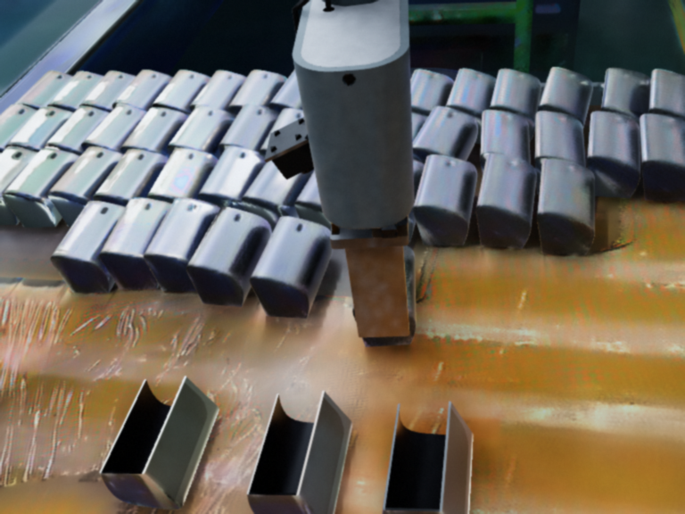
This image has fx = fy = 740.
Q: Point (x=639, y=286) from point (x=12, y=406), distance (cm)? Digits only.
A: 41
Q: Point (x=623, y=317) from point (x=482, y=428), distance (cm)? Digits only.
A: 12
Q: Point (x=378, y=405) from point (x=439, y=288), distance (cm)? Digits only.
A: 10
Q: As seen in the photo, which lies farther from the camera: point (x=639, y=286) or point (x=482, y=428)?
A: point (x=639, y=286)
